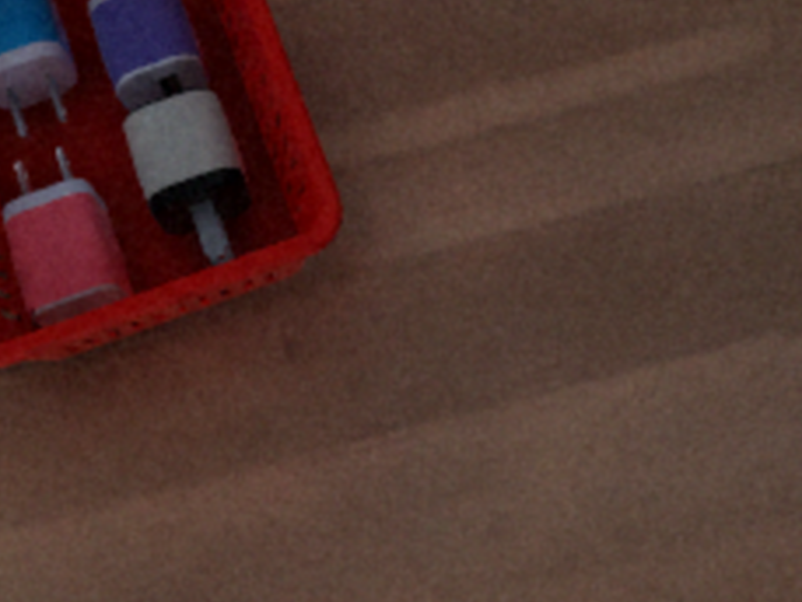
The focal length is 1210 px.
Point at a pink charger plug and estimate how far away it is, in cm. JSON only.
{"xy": [68, 222], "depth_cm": 33.7}
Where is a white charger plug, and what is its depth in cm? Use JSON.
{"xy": [197, 187], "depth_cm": 33.4}
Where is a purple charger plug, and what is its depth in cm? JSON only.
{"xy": [138, 22], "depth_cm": 35.4}
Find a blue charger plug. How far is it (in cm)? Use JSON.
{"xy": [15, 15], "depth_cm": 35.9}
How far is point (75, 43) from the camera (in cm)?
38.8
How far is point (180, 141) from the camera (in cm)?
33.9
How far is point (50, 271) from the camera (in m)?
0.332
